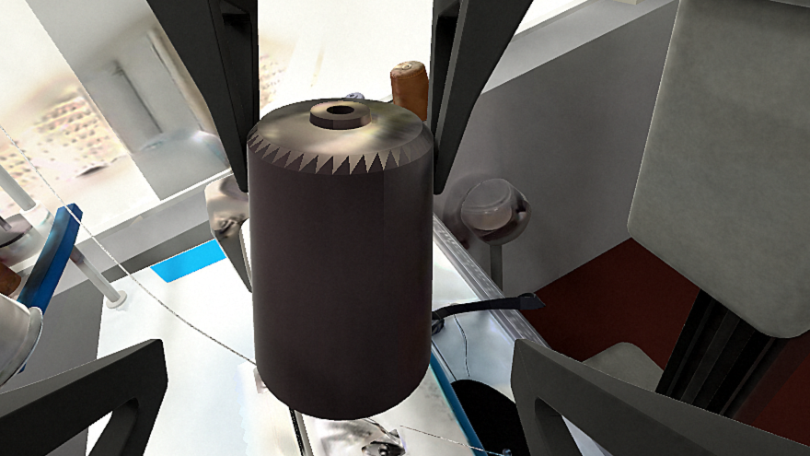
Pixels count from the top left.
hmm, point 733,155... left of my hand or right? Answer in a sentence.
The side of the gripper that point 733,155 is on is the right.
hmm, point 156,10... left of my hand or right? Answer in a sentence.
The side of the gripper that point 156,10 is on is the left.
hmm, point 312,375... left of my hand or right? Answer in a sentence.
The side of the gripper that point 312,375 is on is the left.
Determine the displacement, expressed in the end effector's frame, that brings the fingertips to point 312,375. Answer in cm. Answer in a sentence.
In gripper coordinates, the offset from the fingertips to point 312,375 is 1.0 cm left, 2.8 cm down and 2.9 cm forward.
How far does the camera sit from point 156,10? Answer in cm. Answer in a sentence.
Point 156,10 lies at roughly 11.3 cm from the camera.
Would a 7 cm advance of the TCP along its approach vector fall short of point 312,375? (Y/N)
N
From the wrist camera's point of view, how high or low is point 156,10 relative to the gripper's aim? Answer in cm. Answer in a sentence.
In the eye-in-hand camera, the up/down gap between the gripper's aim and point 156,10 is 8.6 cm up.
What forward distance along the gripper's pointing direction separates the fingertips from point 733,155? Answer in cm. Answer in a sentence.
The approach-axis offset between the TCP and point 733,155 is 23.7 cm.
